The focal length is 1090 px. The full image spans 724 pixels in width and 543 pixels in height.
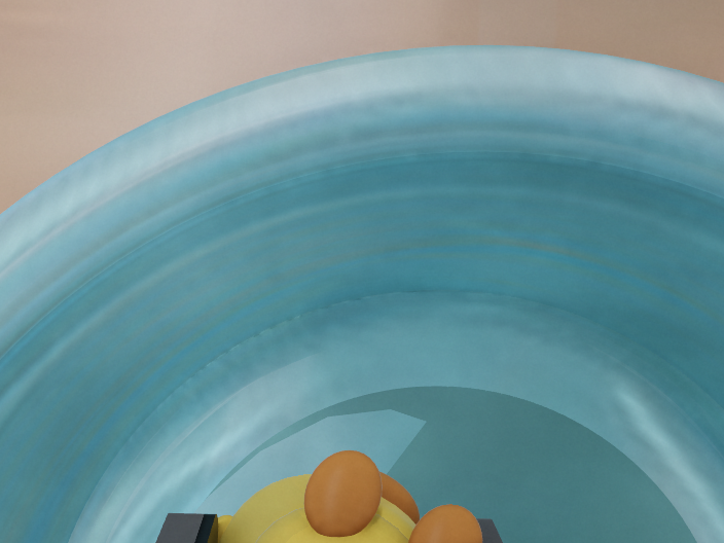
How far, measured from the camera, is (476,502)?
0.251m

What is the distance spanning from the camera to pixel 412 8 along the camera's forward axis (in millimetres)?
265

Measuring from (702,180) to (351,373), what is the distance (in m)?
0.103

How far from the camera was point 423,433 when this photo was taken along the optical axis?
253 millimetres

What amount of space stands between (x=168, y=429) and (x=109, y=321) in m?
0.064

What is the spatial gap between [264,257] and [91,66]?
8.7 centimetres

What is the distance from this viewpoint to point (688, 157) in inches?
6.88

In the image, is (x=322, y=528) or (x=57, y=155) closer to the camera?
(x=322, y=528)

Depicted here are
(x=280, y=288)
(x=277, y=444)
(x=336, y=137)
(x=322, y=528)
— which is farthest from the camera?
(x=277, y=444)

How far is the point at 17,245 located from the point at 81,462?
7.5cm

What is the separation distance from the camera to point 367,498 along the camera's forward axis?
135 millimetres

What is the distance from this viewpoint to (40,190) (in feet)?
0.555

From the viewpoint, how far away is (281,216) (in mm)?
190

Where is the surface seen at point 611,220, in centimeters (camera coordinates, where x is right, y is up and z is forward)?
(4.5, 0.9, 19.9)

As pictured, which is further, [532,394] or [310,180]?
[532,394]

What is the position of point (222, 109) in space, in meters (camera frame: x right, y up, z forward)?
(-0.022, 0.025, 0.171)

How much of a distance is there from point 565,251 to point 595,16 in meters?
0.077

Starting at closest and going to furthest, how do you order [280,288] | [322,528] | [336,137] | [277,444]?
[322,528] → [336,137] → [280,288] → [277,444]

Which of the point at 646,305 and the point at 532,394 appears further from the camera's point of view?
the point at 532,394

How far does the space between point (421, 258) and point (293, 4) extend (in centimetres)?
7.7

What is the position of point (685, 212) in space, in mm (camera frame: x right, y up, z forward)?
(55, 10, 188)

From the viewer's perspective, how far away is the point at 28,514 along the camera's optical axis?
0.217m

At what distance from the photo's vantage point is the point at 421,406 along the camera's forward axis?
0.830 feet
